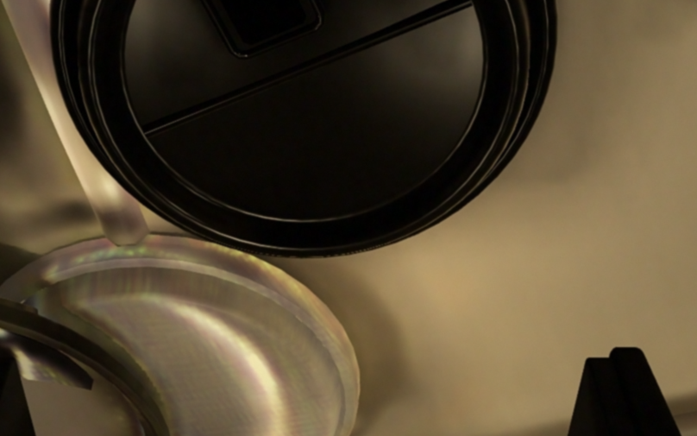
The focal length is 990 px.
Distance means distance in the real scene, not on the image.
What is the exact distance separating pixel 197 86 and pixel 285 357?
0.213ft

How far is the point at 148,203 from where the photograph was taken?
0.19 meters

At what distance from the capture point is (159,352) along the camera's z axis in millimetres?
208

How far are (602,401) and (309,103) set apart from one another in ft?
0.26

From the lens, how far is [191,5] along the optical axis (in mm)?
165

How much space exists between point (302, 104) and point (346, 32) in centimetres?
1.6

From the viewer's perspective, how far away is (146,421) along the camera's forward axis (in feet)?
0.70

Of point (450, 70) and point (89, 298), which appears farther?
point (89, 298)

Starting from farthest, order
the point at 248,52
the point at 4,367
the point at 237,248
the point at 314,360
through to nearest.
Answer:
the point at 314,360 > the point at 237,248 > the point at 248,52 > the point at 4,367

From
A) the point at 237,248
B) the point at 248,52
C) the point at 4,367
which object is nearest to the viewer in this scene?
the point at 4,367

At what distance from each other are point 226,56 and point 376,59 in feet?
0.09

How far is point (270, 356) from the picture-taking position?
20.9 cm

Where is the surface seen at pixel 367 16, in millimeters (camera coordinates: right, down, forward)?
(3, -34, 167)

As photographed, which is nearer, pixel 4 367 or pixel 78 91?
pixel 4 367

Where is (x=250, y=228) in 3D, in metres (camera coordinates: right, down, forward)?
(-0.019, 0.002, 0.191)

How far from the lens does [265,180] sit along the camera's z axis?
0.19m

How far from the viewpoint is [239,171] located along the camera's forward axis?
0.18 m

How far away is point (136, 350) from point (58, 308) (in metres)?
0.02

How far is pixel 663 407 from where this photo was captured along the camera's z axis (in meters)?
0.12

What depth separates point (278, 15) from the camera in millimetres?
163

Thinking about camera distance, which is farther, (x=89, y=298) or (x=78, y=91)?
(x=89, y=298)

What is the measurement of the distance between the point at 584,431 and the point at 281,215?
0.08 m

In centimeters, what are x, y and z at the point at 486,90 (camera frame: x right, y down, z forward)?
(2.4, -2.3, 17.6)
